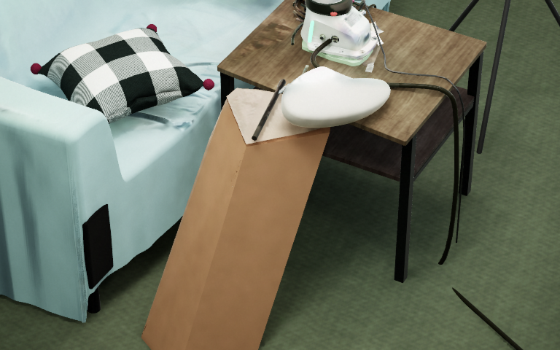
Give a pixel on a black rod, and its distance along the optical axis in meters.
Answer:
[275,97], 4.557 meters

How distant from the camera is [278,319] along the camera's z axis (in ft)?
15.743

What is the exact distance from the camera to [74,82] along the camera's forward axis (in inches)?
185.16

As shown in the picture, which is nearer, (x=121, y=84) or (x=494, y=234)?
(x=121, y=84)

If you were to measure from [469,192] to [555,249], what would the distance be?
0.356 m

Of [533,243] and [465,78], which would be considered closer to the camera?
[533,243]

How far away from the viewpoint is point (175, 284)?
15.208ft

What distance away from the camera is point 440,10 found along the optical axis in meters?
6.041

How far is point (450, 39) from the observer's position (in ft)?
16.058

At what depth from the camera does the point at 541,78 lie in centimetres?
571.6

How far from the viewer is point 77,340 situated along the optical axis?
186.27 inches

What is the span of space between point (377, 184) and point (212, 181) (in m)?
0.863

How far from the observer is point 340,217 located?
514.6 cm

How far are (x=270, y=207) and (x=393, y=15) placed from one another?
0.800m

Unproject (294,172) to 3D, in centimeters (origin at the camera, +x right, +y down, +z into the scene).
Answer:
(4.0, -0.7, 454.5)

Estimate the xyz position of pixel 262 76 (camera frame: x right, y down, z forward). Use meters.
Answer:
(-0.050, -0.277, 4.746)

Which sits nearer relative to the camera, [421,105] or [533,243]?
[421,105]

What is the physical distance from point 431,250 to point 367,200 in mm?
297
